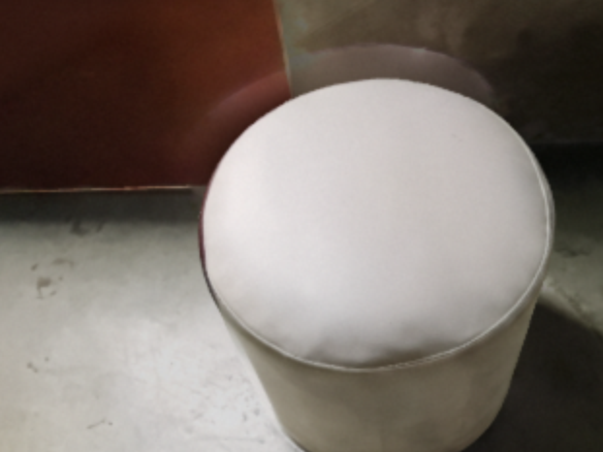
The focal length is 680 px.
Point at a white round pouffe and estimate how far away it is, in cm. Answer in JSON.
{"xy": [351, 187], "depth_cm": 81.0}
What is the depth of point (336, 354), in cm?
71.1
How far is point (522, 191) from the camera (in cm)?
78.1
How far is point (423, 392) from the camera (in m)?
0.756
